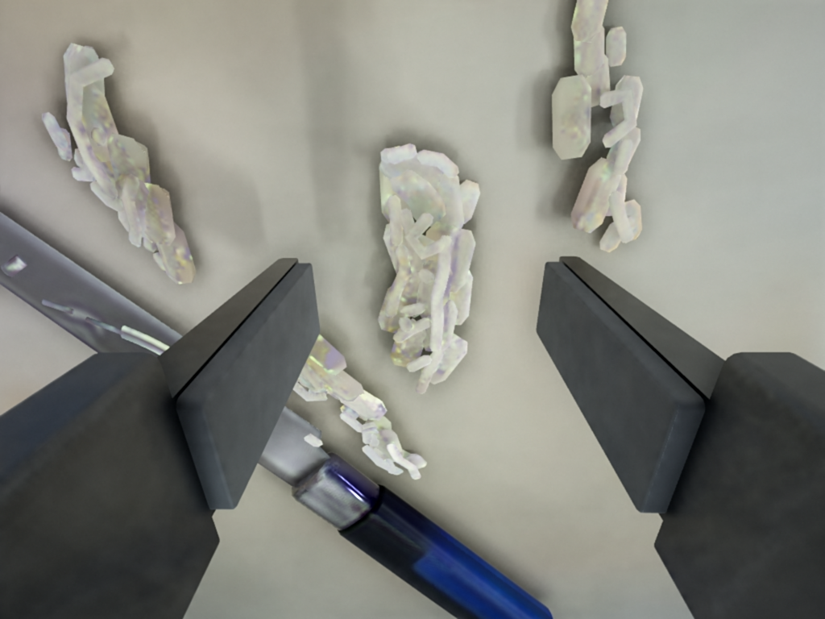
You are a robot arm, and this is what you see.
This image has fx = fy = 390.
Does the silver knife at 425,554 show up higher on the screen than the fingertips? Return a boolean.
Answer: False.
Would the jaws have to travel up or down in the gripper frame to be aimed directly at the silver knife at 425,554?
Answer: Down.
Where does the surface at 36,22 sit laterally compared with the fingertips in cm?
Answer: Left 9.0 centimetres.
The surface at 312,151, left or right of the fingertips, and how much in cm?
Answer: Left 3.0 centimetres.
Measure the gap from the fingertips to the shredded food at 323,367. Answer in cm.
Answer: 4.8 centimetres.
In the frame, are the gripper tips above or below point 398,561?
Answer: Above.
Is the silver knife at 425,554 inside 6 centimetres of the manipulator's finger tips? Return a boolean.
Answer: False
